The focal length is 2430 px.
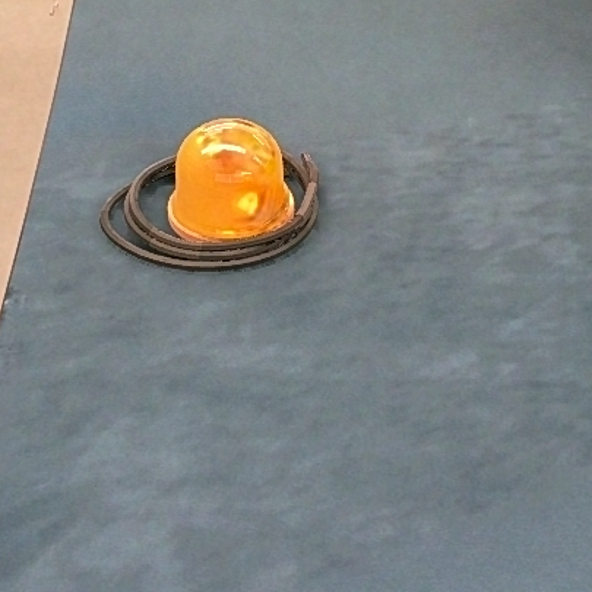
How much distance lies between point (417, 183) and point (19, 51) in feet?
5.449

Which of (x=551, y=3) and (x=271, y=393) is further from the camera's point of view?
(x=551, y=3)

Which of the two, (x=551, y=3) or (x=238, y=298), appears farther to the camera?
(x=551, y=3)

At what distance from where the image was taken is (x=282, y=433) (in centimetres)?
132.6

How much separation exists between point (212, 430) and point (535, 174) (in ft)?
1.025

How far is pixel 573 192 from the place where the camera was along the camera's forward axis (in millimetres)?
1504

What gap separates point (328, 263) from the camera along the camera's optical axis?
1.450 meters

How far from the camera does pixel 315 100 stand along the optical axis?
1.596 metres

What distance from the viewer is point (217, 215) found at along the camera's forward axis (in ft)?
4.765

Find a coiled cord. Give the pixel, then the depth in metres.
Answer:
(250, 247), 1.447 metres

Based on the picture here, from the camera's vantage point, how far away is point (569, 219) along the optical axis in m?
1.481

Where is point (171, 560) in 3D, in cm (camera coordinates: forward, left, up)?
(124.7, 6.4, -13.6)

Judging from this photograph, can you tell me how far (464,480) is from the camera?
1291 millimetres

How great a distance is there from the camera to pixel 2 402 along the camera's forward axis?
1.352 meters

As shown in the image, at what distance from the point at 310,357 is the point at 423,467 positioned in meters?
0.113

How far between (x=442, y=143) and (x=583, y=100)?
0.107 metres

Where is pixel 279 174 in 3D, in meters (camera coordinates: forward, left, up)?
(1.461, 0.010, 0.073)

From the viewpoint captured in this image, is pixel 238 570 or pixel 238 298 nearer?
pixel 238 570
